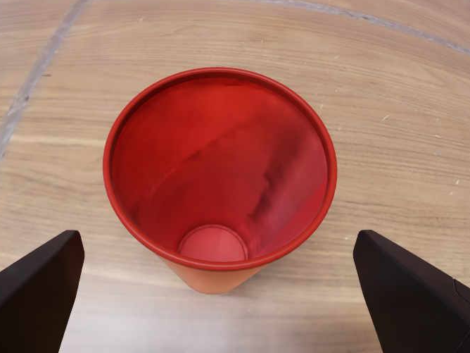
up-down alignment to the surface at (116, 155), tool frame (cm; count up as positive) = +2.0
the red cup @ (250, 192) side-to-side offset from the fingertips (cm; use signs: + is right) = +2.0
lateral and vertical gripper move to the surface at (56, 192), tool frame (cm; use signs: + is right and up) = -12.5, -5.3
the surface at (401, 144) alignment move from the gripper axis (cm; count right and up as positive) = +18.0, -2.2
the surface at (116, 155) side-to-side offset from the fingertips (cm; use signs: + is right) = -3.5
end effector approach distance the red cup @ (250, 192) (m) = 0.081
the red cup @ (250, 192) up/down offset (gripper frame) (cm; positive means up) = -2.3
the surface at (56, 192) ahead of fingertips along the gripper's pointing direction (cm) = 14.0
